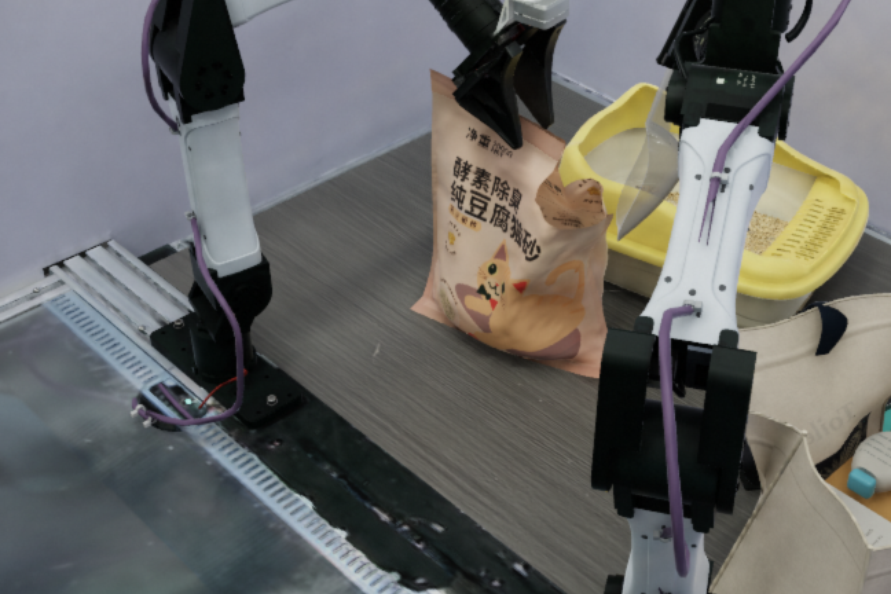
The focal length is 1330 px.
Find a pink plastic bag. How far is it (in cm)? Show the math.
Position in the image: (484, 270)
Endpoints: (506, 351), (525, 116)
Apparent size = √((525 − 506)² + (351 − 116)²) = 236 px
Physical size ≈ 26.5 cm
Distance = focal length × physical size / apparent size = 1330 × 26.5 / 236 = 149.3 cm
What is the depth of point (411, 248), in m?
1.671
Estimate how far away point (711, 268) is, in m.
0.830
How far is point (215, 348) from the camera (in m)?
1.404
